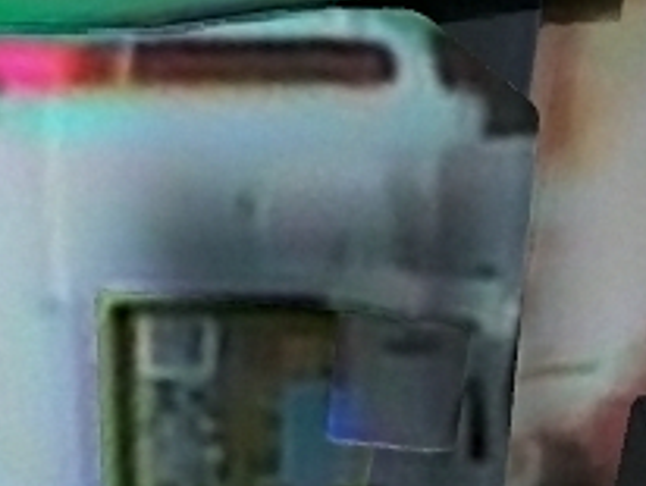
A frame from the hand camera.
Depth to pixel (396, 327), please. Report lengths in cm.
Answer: around 10.8 centimeters
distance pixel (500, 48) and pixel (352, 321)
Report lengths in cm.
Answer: around 3.2 centimeters
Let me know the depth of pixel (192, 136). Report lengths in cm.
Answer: around 10.5 centimeters
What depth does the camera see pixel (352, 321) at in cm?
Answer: around 10.7 centimeters
